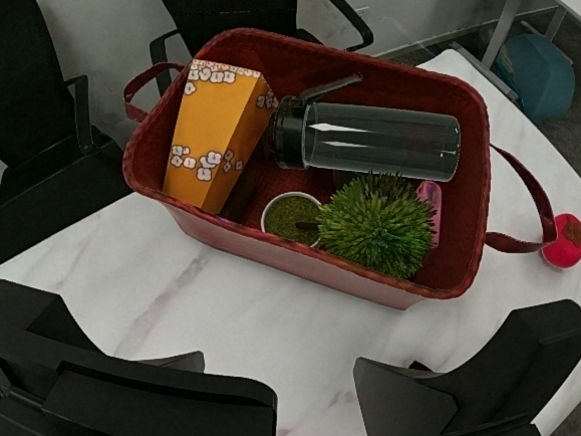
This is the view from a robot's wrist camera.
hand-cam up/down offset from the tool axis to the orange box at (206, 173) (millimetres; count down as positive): -17
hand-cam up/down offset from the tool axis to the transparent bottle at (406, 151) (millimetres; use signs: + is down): -56
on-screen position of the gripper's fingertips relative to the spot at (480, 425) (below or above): above
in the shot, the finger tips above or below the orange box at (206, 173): below
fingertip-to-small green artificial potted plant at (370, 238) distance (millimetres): 144
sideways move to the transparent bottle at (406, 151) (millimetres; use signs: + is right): 124
